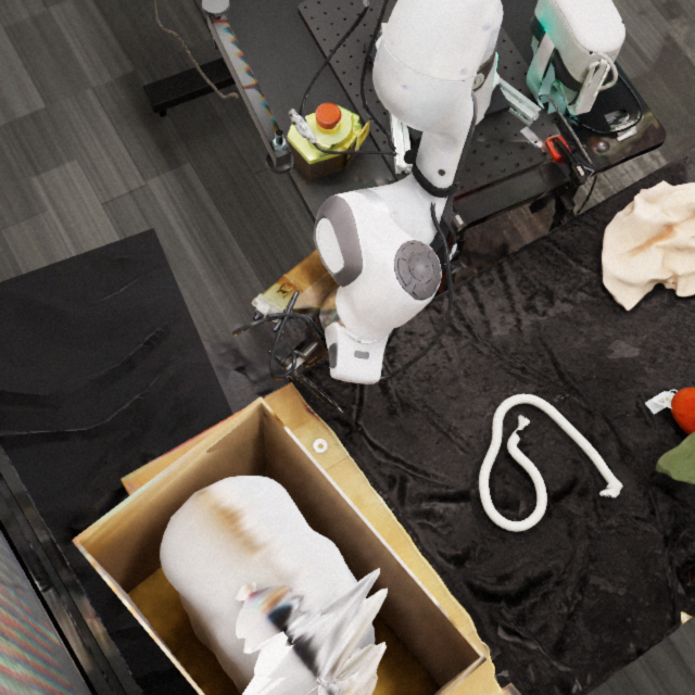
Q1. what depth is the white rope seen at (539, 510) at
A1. about 1.56 metres

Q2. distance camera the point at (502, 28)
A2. about 1.88 metres

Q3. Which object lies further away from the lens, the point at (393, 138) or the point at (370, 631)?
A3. the point at (393, 138)

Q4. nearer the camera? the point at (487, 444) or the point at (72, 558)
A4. the point at (487, 444)

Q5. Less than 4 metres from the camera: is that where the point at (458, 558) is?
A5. yep

